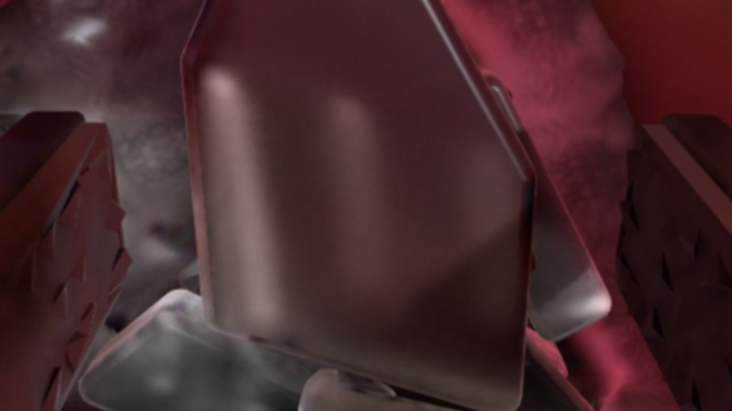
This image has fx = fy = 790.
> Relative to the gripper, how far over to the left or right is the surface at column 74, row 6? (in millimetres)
left by 39
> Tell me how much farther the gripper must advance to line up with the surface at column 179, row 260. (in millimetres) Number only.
28
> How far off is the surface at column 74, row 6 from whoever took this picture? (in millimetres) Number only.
102
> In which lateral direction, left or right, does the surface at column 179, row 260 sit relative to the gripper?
left
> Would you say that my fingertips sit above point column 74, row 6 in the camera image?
no
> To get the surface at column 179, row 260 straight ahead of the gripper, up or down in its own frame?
down
